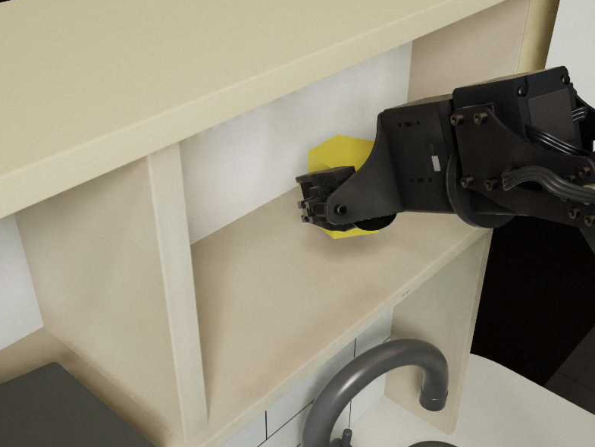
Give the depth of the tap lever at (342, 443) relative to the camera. Approximately 53.8 cm.
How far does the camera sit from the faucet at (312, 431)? Approximately 48.6 cm.
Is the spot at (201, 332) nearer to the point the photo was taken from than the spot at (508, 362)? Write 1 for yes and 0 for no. 1
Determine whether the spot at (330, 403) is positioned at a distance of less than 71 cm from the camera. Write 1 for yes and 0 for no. 1
